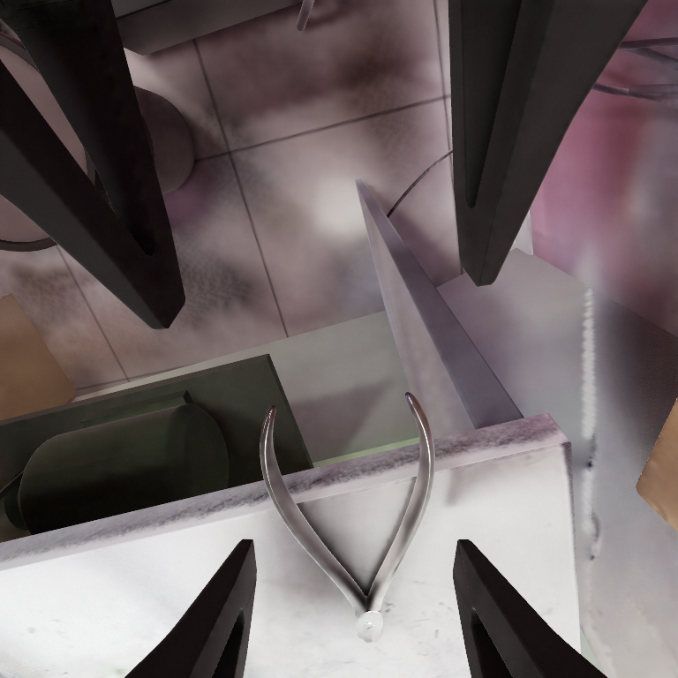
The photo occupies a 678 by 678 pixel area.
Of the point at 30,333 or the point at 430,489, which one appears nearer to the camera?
the point at 430,489

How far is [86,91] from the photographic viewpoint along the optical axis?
81 mm

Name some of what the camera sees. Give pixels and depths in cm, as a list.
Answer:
- metal nippers (305, 535): 11.6 cm

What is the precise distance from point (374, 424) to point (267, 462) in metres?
0.603

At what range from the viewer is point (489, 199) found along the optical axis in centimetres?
7.0

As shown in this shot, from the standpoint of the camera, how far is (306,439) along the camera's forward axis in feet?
2.324

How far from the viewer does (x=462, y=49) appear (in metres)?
0.078

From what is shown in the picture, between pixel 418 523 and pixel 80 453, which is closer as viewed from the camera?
pixel 418 523

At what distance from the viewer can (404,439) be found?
2.085 feet

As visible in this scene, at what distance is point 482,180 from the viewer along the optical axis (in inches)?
2.86

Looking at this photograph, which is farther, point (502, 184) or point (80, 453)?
point (80, 453)

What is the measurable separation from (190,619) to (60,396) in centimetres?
129.4

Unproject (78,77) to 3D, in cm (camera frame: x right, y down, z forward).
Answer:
(-5.2, -5.2, 8.1)

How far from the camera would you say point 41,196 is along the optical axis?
0.060 m

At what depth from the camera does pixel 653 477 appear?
92 millimetres

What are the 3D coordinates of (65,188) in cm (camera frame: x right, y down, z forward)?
(-4.2, -2.3, 6.2)

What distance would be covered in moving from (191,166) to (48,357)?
0.673 m
